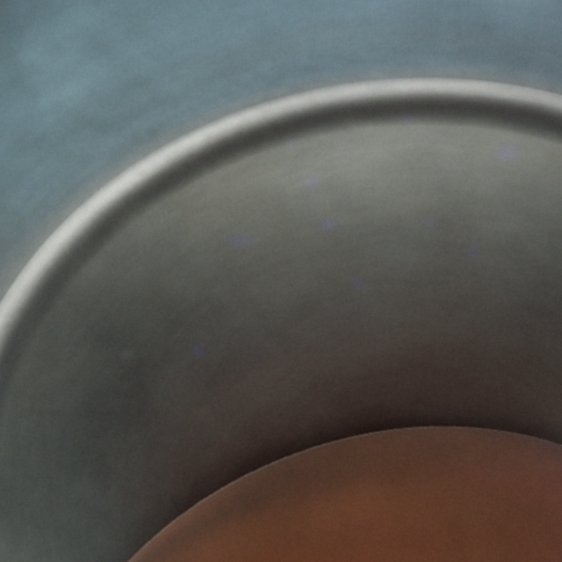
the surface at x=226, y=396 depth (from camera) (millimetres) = 106
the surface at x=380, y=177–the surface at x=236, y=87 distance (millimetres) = 14
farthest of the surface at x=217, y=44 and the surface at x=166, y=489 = surface at x=166, y=489
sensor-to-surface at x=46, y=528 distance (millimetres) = 112
